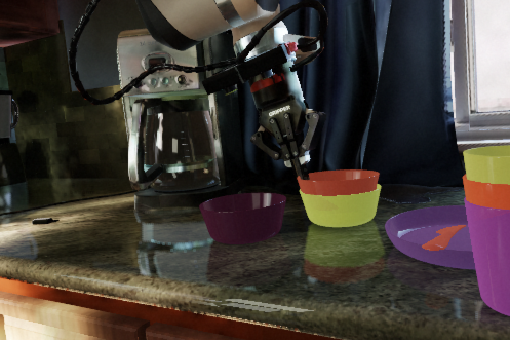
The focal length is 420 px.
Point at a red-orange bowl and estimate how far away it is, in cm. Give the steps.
Location: (328, 182)
Endpoints: (299, 185), (377, 180)
Apparent size = sqrt((377 - 299)**2 + (185 - 180)**2) = 78 px
Actual size ~ 10.9 cm
Depth = focal length * actual size / apparent size = 420 * 10.9 / 78 = 58.7 cm
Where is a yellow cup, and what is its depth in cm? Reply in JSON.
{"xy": [498, 168], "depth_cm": 29.4}
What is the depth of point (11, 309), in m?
0.594
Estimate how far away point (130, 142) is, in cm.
75.6
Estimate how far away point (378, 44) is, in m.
0.892
